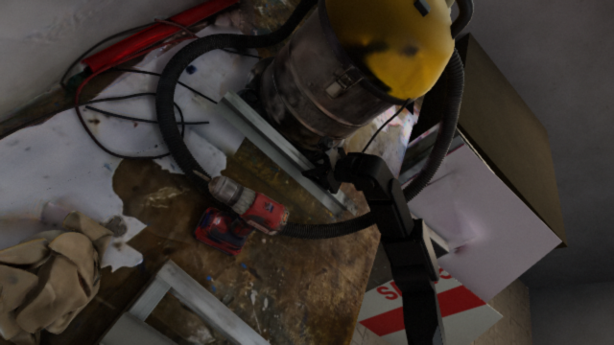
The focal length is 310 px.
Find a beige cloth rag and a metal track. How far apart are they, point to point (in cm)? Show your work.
Beige cloth rag: pixel (38, 262), depth ≈ 46.5 cm
Metal track: pixel (243, 123), depth ≈ 77.9 cm
Offset across the image ≈ 35.4 cm
Depth offset = 77.9 - 46.5 = 31.4 cm
Straight-line distance = sqrt(offset across the image^2 + depth offset^2) = sqrt(35.4^2 + 31.4^2) = 47.3 cm
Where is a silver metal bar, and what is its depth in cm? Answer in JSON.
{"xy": [192, 300], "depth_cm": 60.5}
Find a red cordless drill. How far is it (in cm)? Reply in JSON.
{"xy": [215, 231], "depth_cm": 67.0}
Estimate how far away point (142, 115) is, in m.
0.733
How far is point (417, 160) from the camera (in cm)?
141.2
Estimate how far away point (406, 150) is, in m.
1.394
